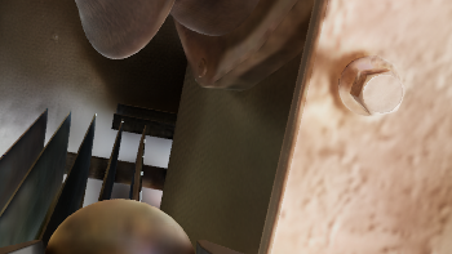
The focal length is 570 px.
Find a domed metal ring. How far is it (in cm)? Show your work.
Location: (125, 227)
Edges: (48, 245), (192, 245)
Span in pixels = 192 - 48 = 144 px
Actual span ≈ 3.8 cm
Distance from the camera = focal length * actual span / span in pixels = 570 * 3.8 / 144 = 15.0 cm
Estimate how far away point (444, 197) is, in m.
0.224
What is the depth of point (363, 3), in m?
0.211
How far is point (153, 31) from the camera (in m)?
0.264
